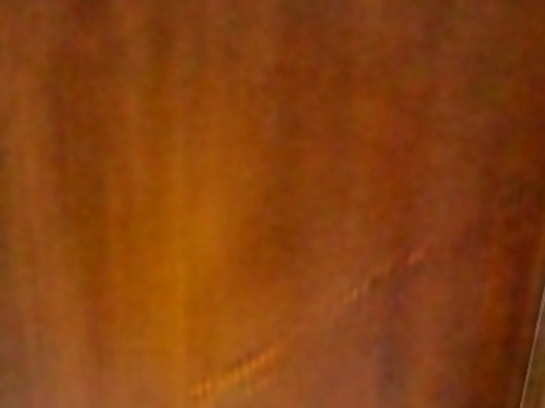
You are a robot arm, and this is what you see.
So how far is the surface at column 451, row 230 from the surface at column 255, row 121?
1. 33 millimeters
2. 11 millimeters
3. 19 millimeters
1.
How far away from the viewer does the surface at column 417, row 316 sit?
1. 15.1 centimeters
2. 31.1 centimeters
1.
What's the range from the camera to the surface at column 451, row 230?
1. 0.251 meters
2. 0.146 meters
2.
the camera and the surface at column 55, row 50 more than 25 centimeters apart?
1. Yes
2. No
2.
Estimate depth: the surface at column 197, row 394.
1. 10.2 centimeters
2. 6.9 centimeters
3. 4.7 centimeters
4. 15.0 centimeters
4.
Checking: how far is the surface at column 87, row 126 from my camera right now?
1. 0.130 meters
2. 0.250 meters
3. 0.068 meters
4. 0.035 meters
1.
